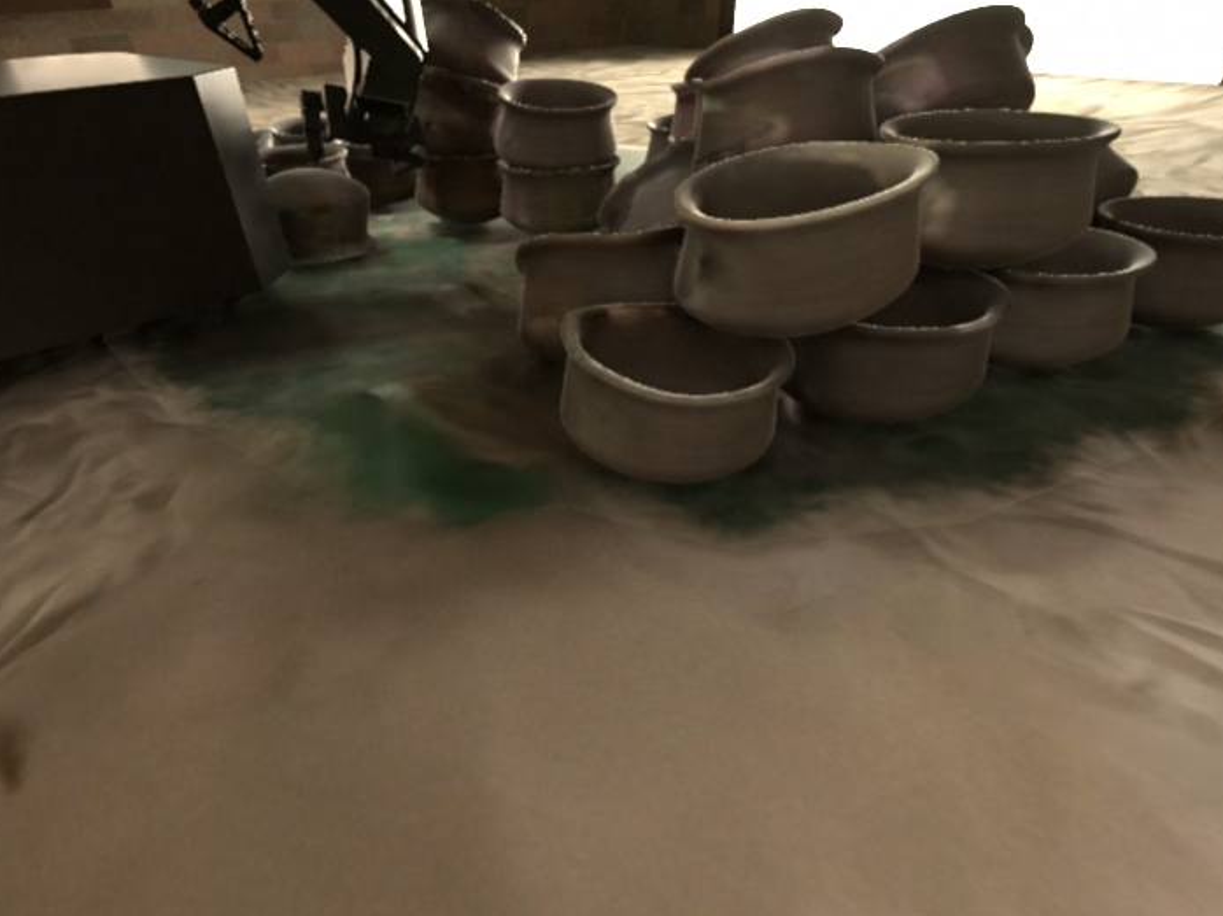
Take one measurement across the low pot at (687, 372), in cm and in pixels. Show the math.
Actual size ≈ 17.0 cm
Edge pixels: (562, 393), (777, 393)
Size in pixels = 777 - 562 = 215 px
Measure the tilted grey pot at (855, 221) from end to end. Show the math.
Actual size ≈ 16.4 cm
Edge pixels: (685, 239), (919, 239)
Size in pixels = 919 - 685 = 234 px
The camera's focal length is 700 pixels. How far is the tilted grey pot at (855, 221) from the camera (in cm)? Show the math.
Depth = focal length * actual size / size in pixels = 700 * 16.4 / 234 = 49.1 cm
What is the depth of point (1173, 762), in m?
0.35
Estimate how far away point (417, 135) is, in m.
0.91
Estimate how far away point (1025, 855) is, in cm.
31.6
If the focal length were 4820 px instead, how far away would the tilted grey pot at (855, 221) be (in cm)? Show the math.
Depth = focal length * actual size / size in pixels = 4820 * 16.4 / 234 = 337.8 cm
